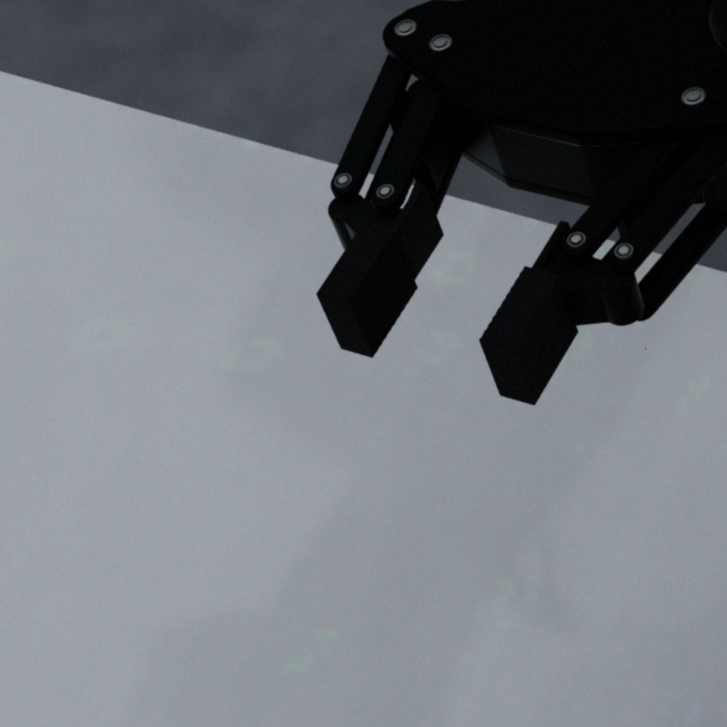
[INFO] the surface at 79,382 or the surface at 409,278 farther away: surface at 79,382
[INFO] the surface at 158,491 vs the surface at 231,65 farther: surface at 231,65
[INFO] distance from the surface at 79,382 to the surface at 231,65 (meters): 1.067
